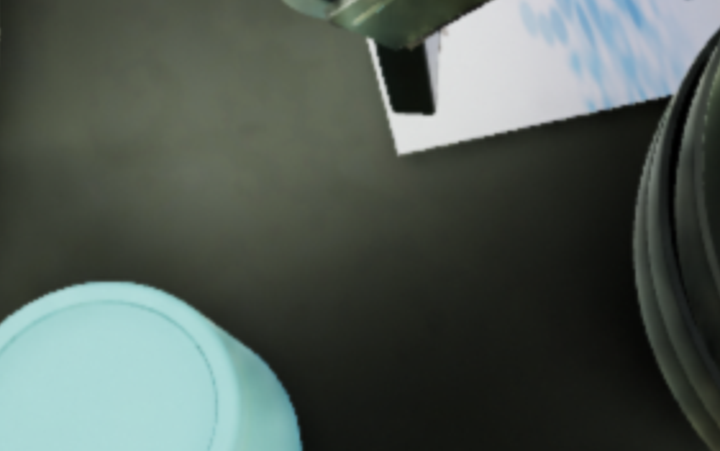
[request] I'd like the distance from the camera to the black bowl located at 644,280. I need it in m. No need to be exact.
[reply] Roughly 0.25 meters.
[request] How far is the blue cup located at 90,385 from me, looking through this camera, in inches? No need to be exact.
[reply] Roughly 8 inches.
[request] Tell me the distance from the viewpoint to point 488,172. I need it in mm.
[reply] Roughly 312 millimeters.
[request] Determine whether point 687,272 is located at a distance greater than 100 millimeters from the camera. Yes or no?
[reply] Yes.
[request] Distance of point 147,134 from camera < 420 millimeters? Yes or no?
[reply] Yes.
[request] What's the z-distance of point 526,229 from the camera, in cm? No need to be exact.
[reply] Roughly 31 centimeters.
